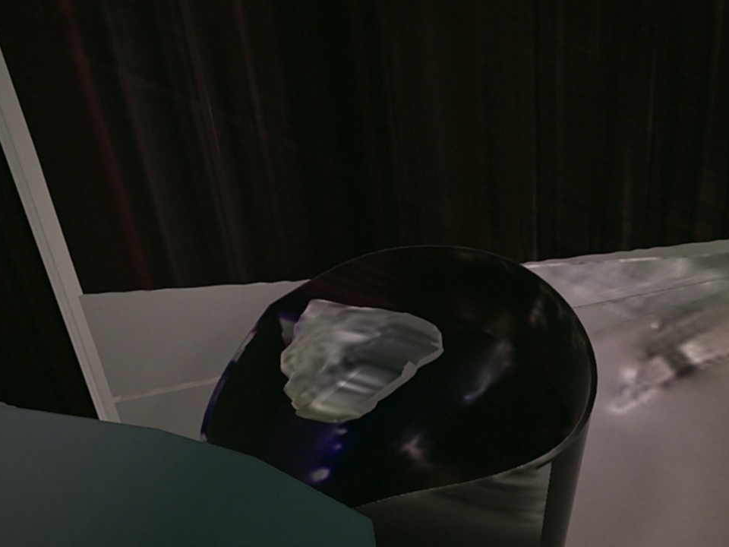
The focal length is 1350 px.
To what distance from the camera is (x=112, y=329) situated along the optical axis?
1120 mm

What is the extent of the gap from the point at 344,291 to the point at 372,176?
0.12 metres

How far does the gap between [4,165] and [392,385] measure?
0.34 metres

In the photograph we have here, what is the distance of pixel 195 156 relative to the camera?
104.7 cm

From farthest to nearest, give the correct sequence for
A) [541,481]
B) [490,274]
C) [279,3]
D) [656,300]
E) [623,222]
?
[656,300], [623,222], [490,274], [279,3], [541,481]

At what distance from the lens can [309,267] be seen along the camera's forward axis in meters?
1.17

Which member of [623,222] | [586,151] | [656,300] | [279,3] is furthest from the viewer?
[656,300]

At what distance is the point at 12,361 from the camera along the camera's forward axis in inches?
48.13

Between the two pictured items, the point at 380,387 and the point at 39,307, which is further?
the point at 39,307

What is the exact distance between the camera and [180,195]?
106.4cm

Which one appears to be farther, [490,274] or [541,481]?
[490,274]

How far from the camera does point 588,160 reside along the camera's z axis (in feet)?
4.03

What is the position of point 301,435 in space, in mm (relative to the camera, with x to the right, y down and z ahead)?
(-49, 125, 1043)

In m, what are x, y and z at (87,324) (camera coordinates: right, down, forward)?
(-0.225, 0.042, 1.106)

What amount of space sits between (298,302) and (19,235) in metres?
0.23

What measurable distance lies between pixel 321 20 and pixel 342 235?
21.4 cm

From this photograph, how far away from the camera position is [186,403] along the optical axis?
1209 millimetres

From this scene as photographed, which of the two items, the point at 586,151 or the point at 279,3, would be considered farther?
the point at 586,151

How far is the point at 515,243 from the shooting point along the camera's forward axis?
1.26 m

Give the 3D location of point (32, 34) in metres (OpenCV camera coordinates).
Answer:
(-0.226, -0.163, 0.929)

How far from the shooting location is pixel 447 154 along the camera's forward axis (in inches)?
45.35

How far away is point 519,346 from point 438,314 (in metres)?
0.07

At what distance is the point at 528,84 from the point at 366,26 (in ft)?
0.57
